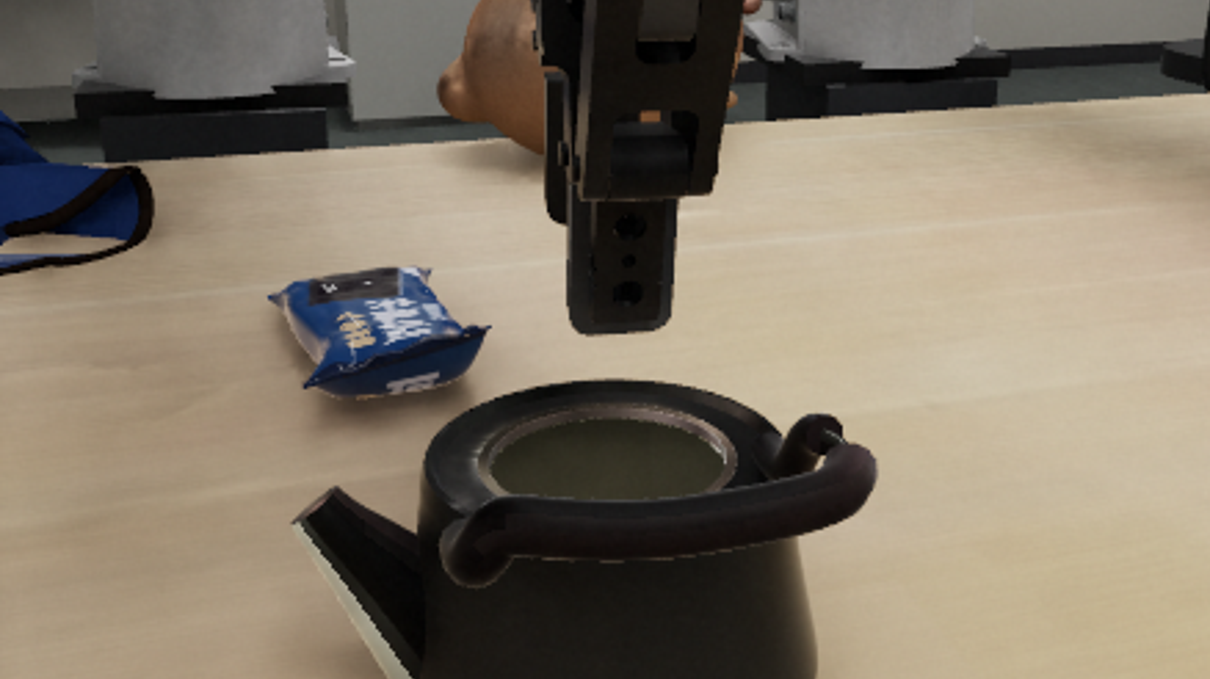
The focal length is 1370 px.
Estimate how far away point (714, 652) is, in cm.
27.8
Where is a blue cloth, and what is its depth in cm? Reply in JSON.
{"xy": [100, 200], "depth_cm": 65.4}
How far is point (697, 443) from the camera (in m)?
0.342
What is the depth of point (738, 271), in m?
0.600
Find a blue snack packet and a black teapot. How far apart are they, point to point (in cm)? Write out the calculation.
Blue snack packet: at (401, 321), depth ≈ 47.4 cm
Black teapot: at (493, 636), depth ≈ 27.5 cm
Difference across the image ≈ 7.9 cm
Depth difference = 47.4 - 27.5 = 19.9 cm
Distance = √(difference across the image² + depth difference²) = √(7.9² + 19.9²) = 21.4 cm
